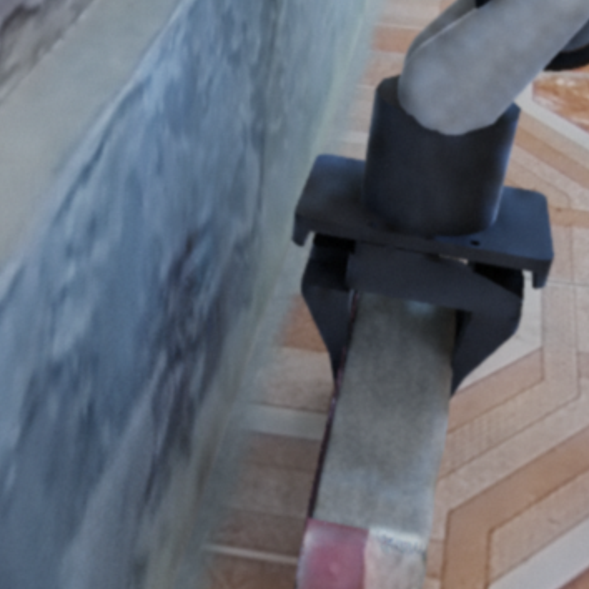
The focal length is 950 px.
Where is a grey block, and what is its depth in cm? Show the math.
Location: (386, 421)
Edge pixels: (313, 482), (434, 504)
Apparent size = √((434 − 313)² + (504 − 482)²) = 123 px
True size ≈ 4.8 cm
Depth = focal length × true size / apparent size = 950 × 4.8 / 123 = 37.1 cm
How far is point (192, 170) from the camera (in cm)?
38.8
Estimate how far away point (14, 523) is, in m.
0.25
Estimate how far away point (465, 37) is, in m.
0.32
